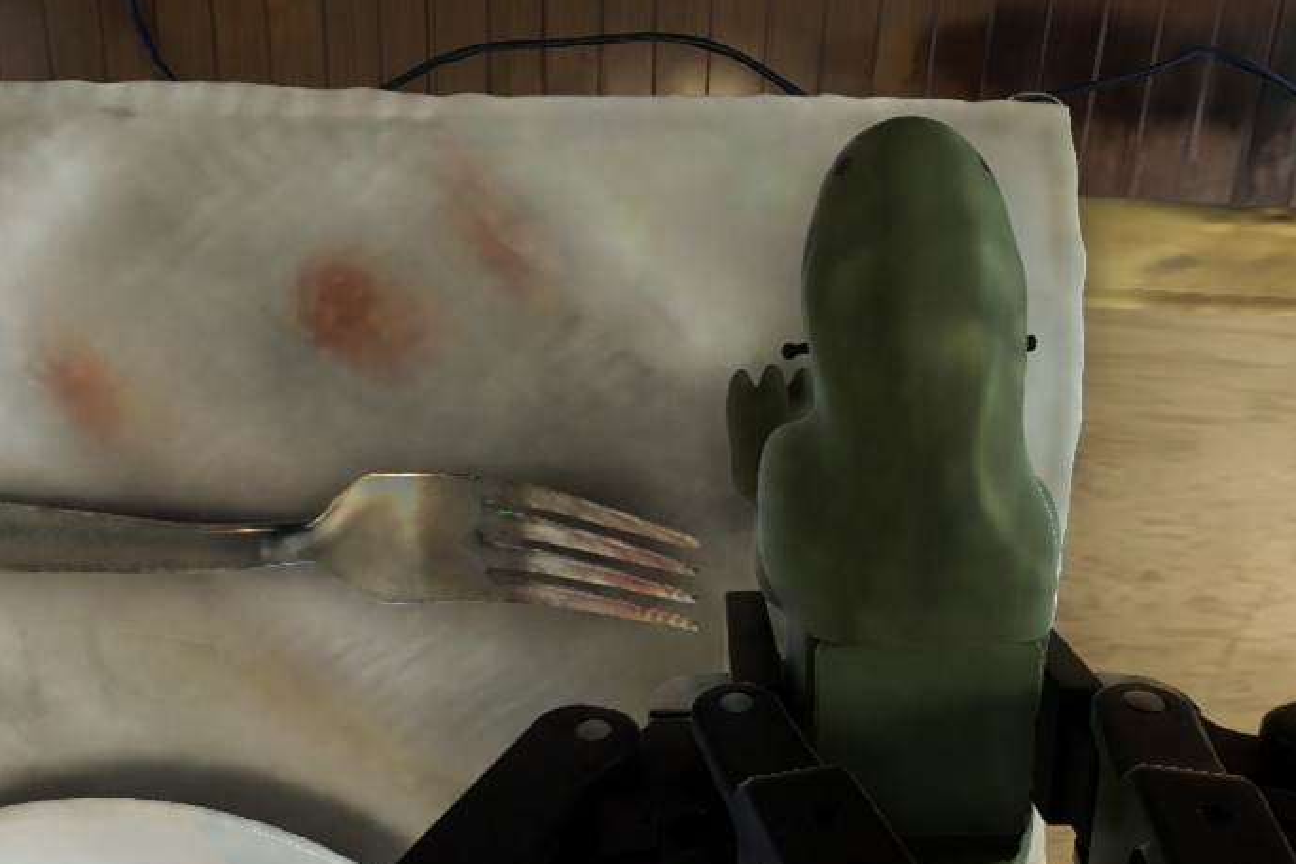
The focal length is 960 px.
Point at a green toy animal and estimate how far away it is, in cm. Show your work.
Pixel: (948, 647)
Opposite edges: (754, 521), (1045, 485)
Size in the image = sqrt((1045 - 754)^2 + (521 - 485)^2) = 293 px
True size: about 4.0 cm
Depth = focal length * true size / size in the image = 960 * 4.0 / 293 = 13.1 cm
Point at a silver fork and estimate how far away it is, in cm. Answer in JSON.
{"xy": [436, 546], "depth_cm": 18.7}
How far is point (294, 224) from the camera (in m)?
0.170
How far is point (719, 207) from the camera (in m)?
0.168
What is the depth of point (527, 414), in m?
0.180
